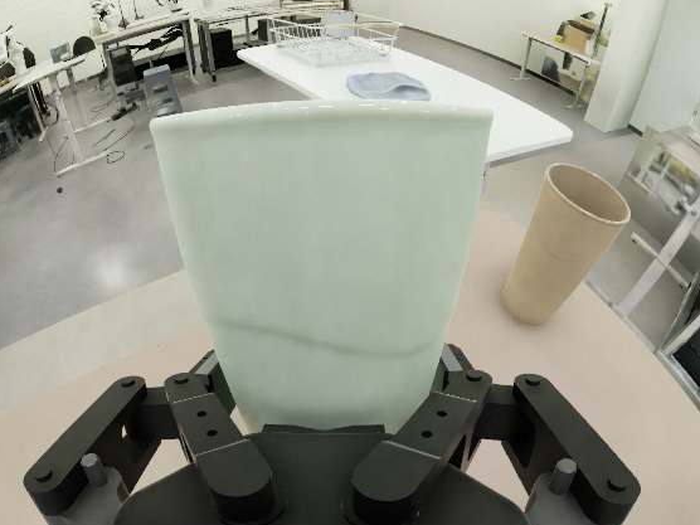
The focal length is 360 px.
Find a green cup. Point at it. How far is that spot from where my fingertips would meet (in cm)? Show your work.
Where the fingertips would meet: at (333, 354), depth ≈ 15.3 cm
Green cup: at (272, 249), depth ≈ 6.3 cm
Forward = object depth - fingertip depth = 6.3 - 15.3 = -9.0 cm
Right of the fingertips ≈ -1.0 cm
Down from the fingertips ≈ -3.7 cm
Straight-line distance = √(forward² + right² + down²) = √((-9.0)² + (-1.0)² + (-3.7)²) = 9.8 cm
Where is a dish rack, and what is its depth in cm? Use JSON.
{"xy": [339, 19], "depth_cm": 109.0}
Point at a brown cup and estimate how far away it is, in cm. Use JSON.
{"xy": [569, 203], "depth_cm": 23.9}
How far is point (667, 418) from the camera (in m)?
0.267
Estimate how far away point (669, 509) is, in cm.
20.1
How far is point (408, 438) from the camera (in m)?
0.070
